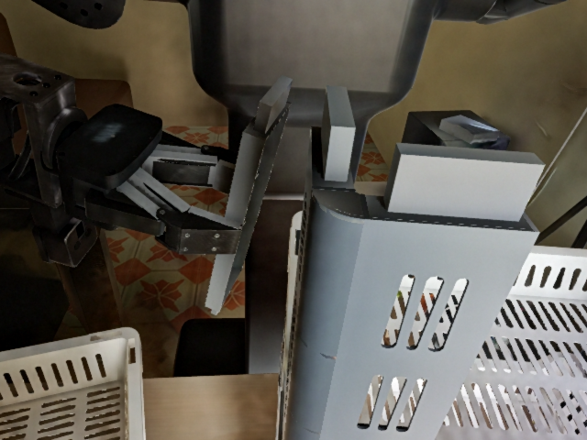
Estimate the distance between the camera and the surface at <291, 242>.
About 40.8 cm
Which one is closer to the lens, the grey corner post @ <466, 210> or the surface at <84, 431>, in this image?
The grey corner post @ <466, 210>
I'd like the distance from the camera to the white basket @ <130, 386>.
About 51.5 cm
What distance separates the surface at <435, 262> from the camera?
About 12.9 cm
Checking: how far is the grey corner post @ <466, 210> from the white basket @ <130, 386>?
About 50.9 cm
